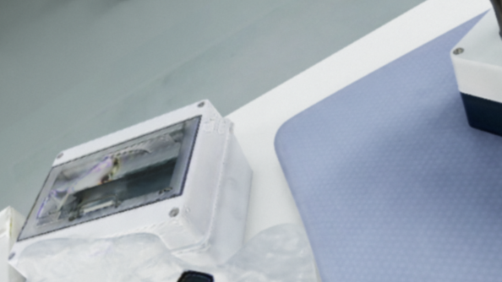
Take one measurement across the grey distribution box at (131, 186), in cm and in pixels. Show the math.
Actual size ~ 20.8 cm
Opposite edges: (38, 193), (251, 179)
Size in pixels = sqrt((251 - 38)**2 + (193 - 179)**2) = 213 px
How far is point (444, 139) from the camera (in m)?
0.406
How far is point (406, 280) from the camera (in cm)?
34.3
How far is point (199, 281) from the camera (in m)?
0.401
